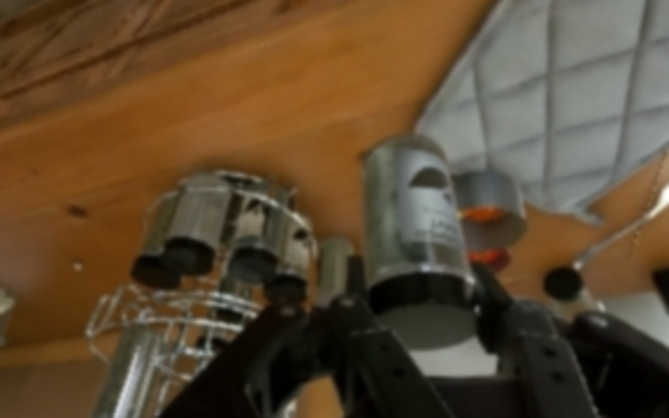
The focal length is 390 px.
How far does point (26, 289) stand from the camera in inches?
24.11

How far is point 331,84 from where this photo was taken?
322 millimetres

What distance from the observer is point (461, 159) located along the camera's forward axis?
0.356m

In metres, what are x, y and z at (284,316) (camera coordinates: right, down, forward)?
(-0.014, 0.032, 0.113)

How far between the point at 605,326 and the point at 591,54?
239 mm

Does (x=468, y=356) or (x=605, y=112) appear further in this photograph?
(x=468, y=356)

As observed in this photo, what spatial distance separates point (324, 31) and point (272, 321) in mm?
241

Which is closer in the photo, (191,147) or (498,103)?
(498,103)

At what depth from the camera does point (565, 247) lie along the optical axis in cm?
46.0

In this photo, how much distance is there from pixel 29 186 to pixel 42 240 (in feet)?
0.355

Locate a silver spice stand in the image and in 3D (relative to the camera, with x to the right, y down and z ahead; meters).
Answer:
(235, 177), at (-0.097, -0.029, 0.397)

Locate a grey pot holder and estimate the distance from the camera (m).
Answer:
[588,68], 0.286 m

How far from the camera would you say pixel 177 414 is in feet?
0.256

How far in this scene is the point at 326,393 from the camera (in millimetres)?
518

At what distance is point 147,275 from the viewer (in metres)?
0.350

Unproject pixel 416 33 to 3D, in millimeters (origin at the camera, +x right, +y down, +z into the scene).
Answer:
(60, -123, 288)

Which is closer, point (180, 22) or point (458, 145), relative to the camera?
point (458, 145)

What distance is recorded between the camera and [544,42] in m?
0.275

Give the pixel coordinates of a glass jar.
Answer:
(398, 191)

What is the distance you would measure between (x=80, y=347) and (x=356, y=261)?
2.581ft
